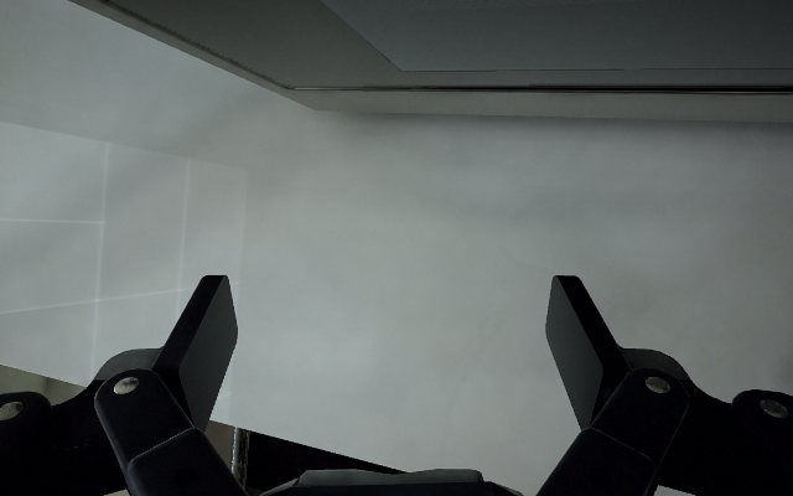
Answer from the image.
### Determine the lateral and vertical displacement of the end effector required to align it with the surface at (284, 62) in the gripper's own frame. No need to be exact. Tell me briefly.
2 inches left and 1 inch up, roughly.

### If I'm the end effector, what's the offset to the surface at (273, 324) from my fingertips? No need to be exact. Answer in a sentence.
The fingertips need to go 4 inches left, 7 inches down and 8 inches forward.

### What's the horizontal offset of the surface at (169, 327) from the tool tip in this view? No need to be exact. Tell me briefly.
8 inches left to line up with the surface at (169, 327).

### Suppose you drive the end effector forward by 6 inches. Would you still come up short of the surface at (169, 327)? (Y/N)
Y

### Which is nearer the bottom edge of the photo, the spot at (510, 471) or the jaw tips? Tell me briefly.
The spot at (510, 471) is closer to the bottom edge than the jaw tips.

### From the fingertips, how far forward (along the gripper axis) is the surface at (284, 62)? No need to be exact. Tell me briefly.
6 inches along the approach axis.

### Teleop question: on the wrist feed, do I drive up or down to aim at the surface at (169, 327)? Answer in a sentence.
I'd say down.

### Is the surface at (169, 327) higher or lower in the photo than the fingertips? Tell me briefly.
The surface at (169, 327) is lower in the photo.

